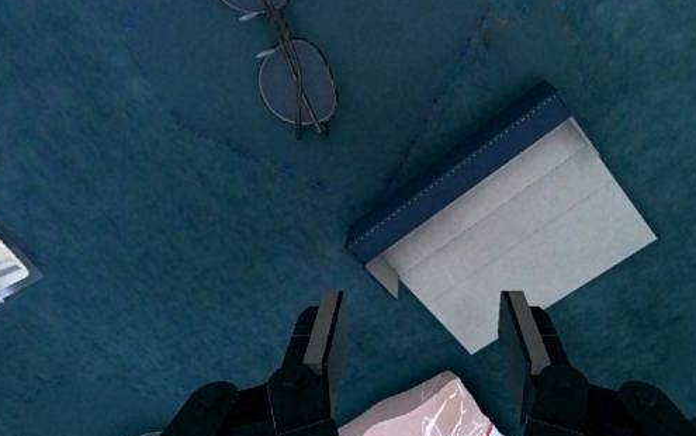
[request] Which object, the point at x=397, y=425 or the point at x=425, y=179, has more distance to the camera? Return JSON.
[reply] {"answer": "point at x=397, y=425"}
[request] From this vantage point, how far off is the glasses case located at x=536, y=242, in inches? Return JSON.
[reply] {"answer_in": 12.8}
[request] What depth does the camera see the eyeglasses located at x=294, y=90 at, in inches? Return JSON.
[reply] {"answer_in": 11.9}
[request] What distance is the point at x=221, y=419 from the camera at, in inches? Return JSON.
[reply] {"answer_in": 5.0}
[request] I want to know how far the point at x=326, y=433 is from the camera. Answer in inches. Return JSON.
[reply] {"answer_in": 4.5}
